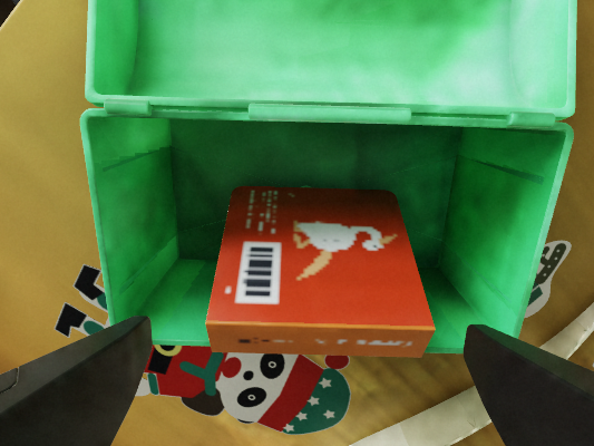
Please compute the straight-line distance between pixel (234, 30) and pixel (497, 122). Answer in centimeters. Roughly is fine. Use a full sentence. Going straight from pixel (234, 30) to pixel (497, 122) covers 9 centimeters.
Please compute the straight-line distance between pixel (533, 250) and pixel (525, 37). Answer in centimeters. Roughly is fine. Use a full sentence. Going straight from pixel (533, 250) to pixel (525, 37) covers 7 centimeters.
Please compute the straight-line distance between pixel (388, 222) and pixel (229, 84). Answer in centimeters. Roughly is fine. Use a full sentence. Going straight from pixel (388, 222) to pixel (229, 84) covers 8 centimeters.
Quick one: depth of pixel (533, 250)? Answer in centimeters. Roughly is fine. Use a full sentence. The range from the camera to pixel (533, 250) is 12 centimeters.
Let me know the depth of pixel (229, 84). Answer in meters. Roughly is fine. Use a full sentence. The distance between the lens and pixel (229, 84) is 0.13 meters.
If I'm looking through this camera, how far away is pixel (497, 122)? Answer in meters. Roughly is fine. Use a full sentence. Pixel (497, 122) sits 0.11 meters from the camera.
